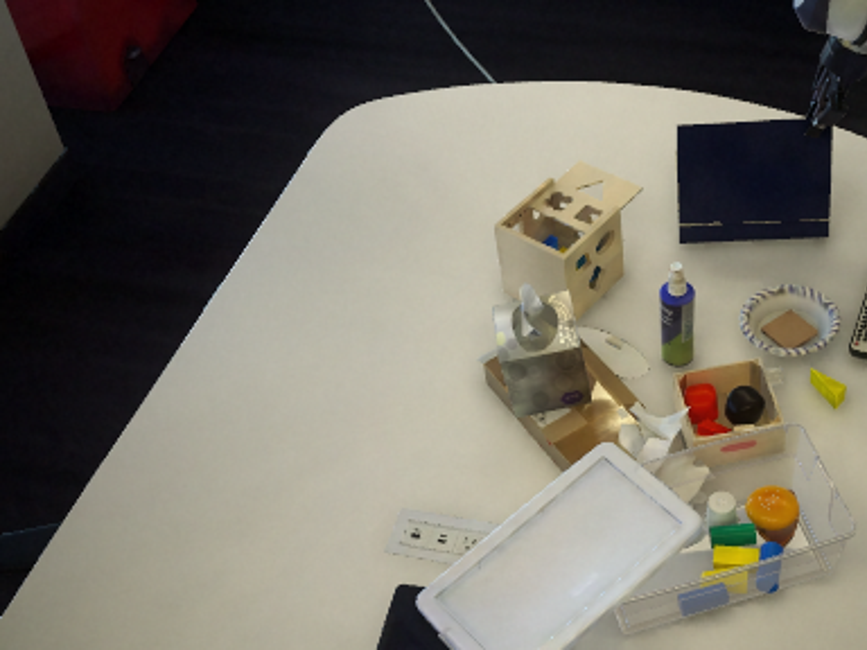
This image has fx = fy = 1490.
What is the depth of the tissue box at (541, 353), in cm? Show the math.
True size: about 11.5 cm
Edge pixels: (499, 363), (582, 345)
Apparent size = sqrt((582 - 499)^2 + (363 - 345)^2) = 85 px
Distance from the camera = focal length * true size / apparent size = 1490 * 11.5 / 85 = 201.6 cm
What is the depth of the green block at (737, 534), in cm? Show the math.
True size: about 6.2 cm
Edge pixels: (709, 536), (756, 534)
Apparent size = sqrt((756 - 709)^2 + (536 - 534)^2) = 47 px
Distance from the camera = focal length * true size / apparent size = 1490 * 6.2 / 47 = 196.6 cm
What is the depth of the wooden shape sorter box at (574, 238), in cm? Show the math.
True size: about 19.8 cm
Edge pixels: (504, 214), (622, 255)
Apparent size = sqrt((622 - 504)^2 + (255 - 214)^2) = 125 px
Distance from the camera = focal length * true size / apparent size = 1490 * 19.8 / 125 = 236.0 cm
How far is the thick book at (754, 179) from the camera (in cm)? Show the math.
True size: about 24.0 cm
Edge pixels: (677, 183), (830, 177)
Apparent size = sqrt((830 - 677)^2 + (183 - 177)^2) = 153 px
Distance from the camera = focal length * true size / apparent size = 1490 * 24.0 / 153 = 233.7 cm
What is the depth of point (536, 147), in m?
2.625
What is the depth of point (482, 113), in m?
2.705
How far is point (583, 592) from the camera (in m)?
1.823
